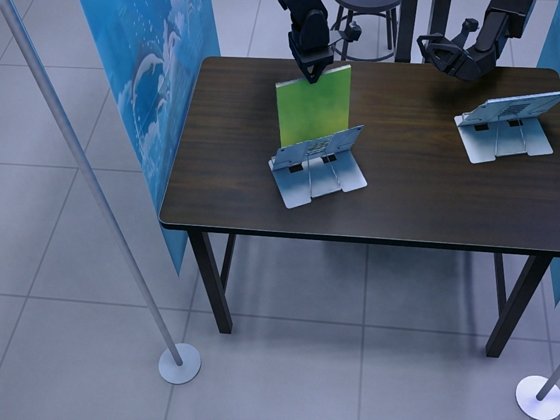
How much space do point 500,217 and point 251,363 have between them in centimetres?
98.7

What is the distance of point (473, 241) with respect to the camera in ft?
4.74

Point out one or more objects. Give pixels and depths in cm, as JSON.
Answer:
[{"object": "white folding reading stand", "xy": [522, 139], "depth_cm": 161.1}]

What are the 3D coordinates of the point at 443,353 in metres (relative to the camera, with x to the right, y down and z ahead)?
(0.530, 0.465, 2.070)

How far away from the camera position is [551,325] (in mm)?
2103

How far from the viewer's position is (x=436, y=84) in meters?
1.75

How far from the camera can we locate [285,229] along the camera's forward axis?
1.50 metres

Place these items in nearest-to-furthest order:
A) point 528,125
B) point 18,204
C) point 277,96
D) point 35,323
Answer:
point 277,96
point 528,125
point 35,323
point 18,204

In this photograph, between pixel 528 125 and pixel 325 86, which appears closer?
pixel 325 86

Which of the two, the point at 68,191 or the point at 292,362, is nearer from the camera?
the point at 292,362

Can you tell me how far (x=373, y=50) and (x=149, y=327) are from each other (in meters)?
1.63

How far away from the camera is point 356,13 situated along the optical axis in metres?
2.80

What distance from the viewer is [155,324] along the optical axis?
2.19 metres

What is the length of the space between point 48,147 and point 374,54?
1506 millimetres

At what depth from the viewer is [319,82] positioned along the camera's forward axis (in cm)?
135.9

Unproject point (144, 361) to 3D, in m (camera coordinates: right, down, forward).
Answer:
(-0.450, 0.504, 2.116)

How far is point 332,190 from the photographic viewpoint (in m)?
1.55

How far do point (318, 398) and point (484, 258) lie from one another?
2.572 ft
